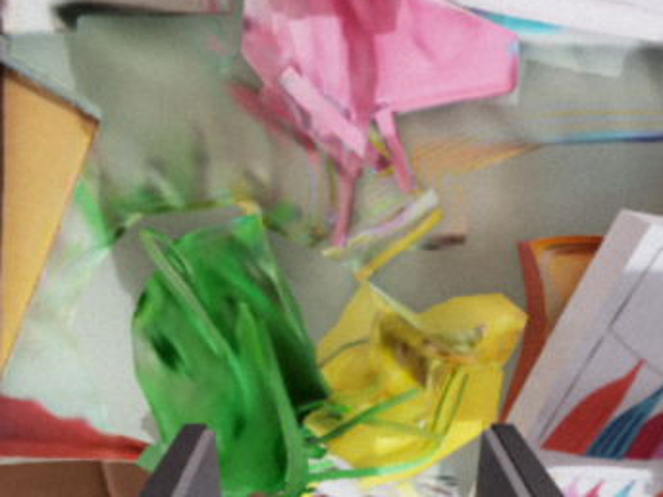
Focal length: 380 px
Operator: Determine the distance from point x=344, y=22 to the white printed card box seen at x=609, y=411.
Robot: 26.1cm
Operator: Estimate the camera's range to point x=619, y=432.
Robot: 21.8cm
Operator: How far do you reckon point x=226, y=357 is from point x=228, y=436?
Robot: 4.5cm
